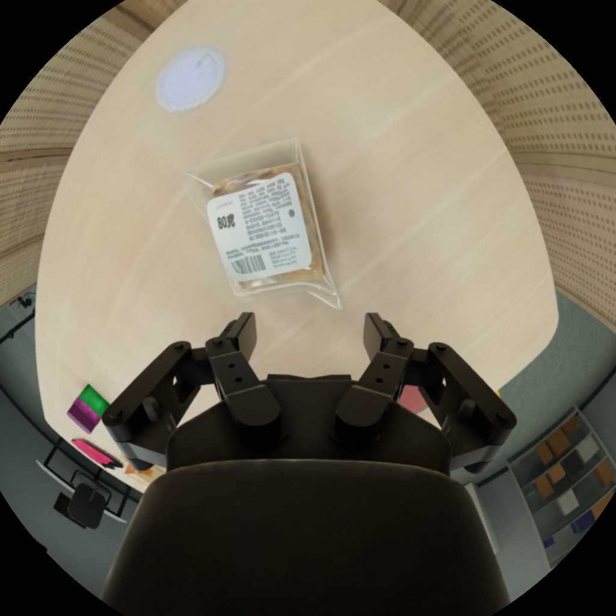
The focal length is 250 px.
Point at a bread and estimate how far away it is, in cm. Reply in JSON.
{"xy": [271, 203], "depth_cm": 15.7}
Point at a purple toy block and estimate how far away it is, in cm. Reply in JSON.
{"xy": [80, 408], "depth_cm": 28.9}
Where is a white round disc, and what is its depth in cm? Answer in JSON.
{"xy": [195, 73], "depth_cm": 13.7}
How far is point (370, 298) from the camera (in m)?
0.245
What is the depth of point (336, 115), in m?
0.165
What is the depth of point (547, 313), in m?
0.251
